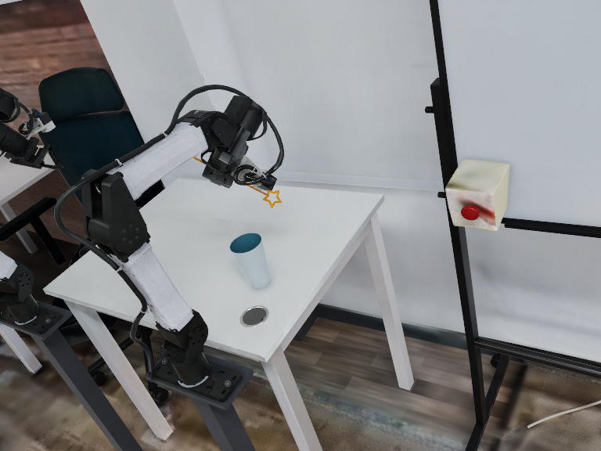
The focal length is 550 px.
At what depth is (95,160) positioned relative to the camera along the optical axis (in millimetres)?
2110

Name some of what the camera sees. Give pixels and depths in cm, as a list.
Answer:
- cream box (484, 194): 103.4 cm
- cup (252, 253): 124.3 cm

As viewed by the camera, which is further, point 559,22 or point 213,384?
point 213,384

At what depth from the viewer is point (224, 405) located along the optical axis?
3.390 feet

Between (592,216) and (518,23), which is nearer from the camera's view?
(518,23)

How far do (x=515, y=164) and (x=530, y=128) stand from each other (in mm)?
84

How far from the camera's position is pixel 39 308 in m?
1.433

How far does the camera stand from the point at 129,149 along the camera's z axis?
2.000 metres

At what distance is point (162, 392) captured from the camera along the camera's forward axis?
6.931 feet

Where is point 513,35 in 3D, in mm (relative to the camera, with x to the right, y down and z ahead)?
(363, -323, 932)

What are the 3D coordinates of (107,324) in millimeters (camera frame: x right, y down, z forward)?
(-653, 335, 1853)

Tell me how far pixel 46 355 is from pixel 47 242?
0.918 meters

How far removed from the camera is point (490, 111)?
3.396ft

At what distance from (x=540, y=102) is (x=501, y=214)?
230 mm

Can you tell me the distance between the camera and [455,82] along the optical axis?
103.7 cm

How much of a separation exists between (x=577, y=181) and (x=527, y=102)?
18.2 cm

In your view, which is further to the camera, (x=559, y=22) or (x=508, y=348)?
(x=508, y=348)

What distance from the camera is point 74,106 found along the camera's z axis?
210.5 cm
